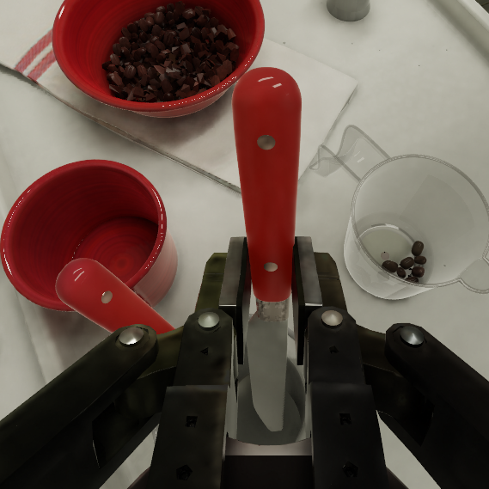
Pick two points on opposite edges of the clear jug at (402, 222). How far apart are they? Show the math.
Real span ≈ 8.7 cm
Edges: (399, 155), (407, 297)
Apparent span = √((407 − 399)² + (297 − 155)²) = 142 px
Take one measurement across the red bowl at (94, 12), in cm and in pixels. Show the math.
Real span ≈ 16.4 cm
Edges: (61, 5), (256, 58)
Apparent span = √((256 − 61)² + (58 − 5)²) = 202 px
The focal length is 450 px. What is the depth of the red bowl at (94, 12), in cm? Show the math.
Depth = focal length × real span ÷ apparent span = 450 × 16.4 ÷ 202 = 36.5 cm
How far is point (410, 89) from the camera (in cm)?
40.3
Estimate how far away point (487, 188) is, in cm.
36.2
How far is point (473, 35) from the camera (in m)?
0.42
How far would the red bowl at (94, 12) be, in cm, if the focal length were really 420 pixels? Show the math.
Depth = focal length × real span ÷ apparent span = 420 × 16.4 ÷ 202 = 34.1 cm
